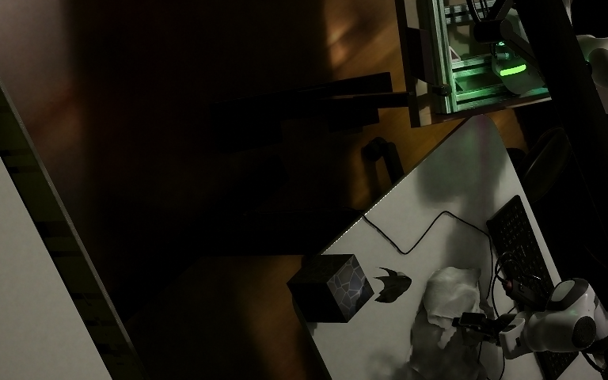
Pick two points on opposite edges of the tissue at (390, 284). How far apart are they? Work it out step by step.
True size ~ 7.5 cm
Edge pixels: (387, 303), (394, 270)
Apparent size = sqrt((394 - 387)**2 + (303 - 270)**2) = 34 px
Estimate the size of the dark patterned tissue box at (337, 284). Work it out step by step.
True size ~ 16.0 cm
Edge pixels: (298, 305), (363, 271)
Apparent size = sqrt((363 - 298)**2 + (305 - 271)**2) = 73 px
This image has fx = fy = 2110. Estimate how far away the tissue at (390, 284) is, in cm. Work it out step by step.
Depth = focal length * true size / apparent size = 2110 * 7.5 / 34 = 465.4 cm
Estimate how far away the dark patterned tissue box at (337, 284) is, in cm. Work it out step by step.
Depth = focal length * true size / apparent size = 2110 * 16.0 / 73 = 462.5 cm
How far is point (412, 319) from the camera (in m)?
4.807
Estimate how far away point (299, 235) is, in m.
5.000
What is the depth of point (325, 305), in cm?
449.0
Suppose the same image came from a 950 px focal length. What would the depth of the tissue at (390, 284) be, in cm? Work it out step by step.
Depth = focal length * true size / apparent size = 950 * 7.5 / 34 = 209.6 cm
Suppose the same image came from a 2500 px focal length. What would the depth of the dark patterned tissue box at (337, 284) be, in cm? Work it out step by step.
Depth = focal length * true size / apparent size = 2500 * 16.0 / 73 = 547.9 cm
